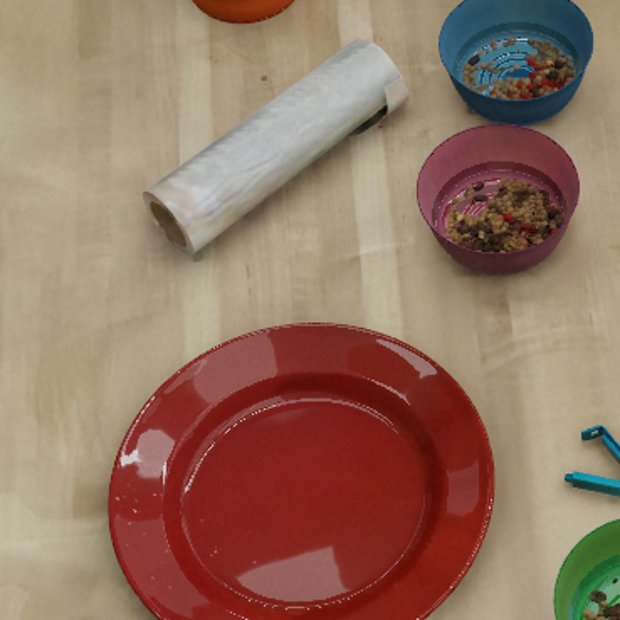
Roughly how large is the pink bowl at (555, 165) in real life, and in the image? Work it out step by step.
Real span ≈ 12.1 cm
Endpoints: (444, 250), (554, 140)
Span in pixels = √((554 - 444)² + (250 - 140)²) = 156 px
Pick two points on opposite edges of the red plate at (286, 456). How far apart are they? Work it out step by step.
Real span ≈ 25.9 cm
Endpoints: (107, 494), (493, 494)
Span in pixels = 493 - 107 = 386 px
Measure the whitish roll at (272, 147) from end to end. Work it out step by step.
Real span ≈ 21.6 cm
Endpoints: (159, 228), (392, 62)
Span in pixels = √((392 - 159)² + (228 - 62)²) = 286 px
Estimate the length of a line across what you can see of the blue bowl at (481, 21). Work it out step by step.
Real span ≈ 11.7 cm
Endpoints: (440, 55), (591, 55)
Span in pixels = 591 - 440 = 151 px
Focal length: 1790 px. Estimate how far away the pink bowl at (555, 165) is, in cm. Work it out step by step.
Distance from the camera = focal length · real span / span in pixels = 1790 · 12.1 / 156 = 138.8 cm
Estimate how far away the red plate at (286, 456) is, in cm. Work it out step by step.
Distance from the camera = focal length · real span / span in pixels = 1790 · 25.9 / 386 = 120.1 cm
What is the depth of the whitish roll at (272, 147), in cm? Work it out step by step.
Distance from the camera = focal length · real span / span in pixels = 1790 · 21.6 / 286 = 135.2 cm
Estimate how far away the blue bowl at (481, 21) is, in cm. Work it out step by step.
Distance from the camera = focal length · real span / span in pixels = 1790 · 11.7 / 151 = 138.7 cm
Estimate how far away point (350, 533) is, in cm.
120.7
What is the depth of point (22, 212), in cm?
136.2
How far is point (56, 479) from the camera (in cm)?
123.9
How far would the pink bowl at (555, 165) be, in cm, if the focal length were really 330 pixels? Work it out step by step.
Distance from the camera = focal length · real span / span in pixels = 330 · 12.1 / 156 = 25.6 cm
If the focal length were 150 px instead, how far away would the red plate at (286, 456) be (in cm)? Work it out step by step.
Distance from the camera = focal length · real span / span in pixels = 150 · 25.9 / 386 = 10.1 cm
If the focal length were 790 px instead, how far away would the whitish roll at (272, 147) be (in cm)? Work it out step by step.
Distance from the camera = focal length · real span / span in pixels = 790 · 21.6 / 286 = 59.7 cm
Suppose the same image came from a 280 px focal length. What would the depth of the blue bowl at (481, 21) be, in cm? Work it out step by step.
Distance from the camera = focal length · real span / span in pixels = 280 · 11.7 / 151 = 21.7 cm
